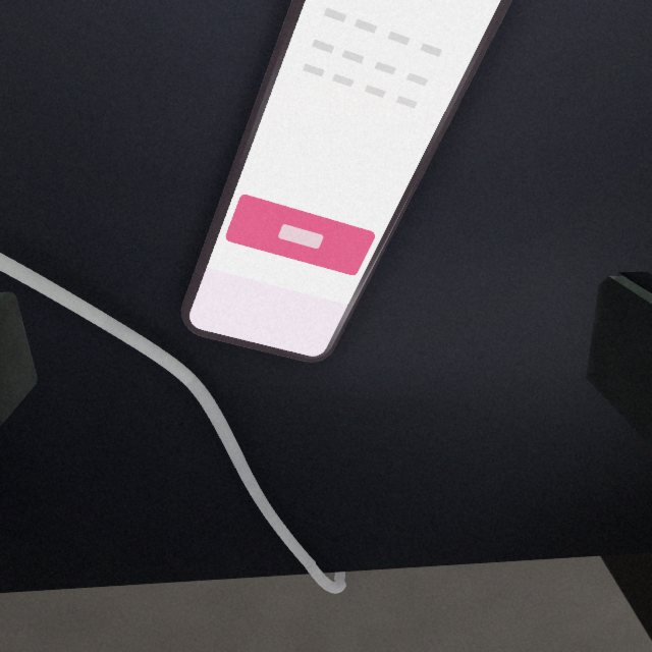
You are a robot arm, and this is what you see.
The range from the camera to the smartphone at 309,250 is 18 centimetres.
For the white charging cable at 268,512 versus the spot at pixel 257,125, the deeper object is the white charging cable at 268,512.
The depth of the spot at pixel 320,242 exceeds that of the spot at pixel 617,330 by 11 centimetres.
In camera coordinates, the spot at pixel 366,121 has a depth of 16 centimetres.
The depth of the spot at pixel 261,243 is 18 centimetres.
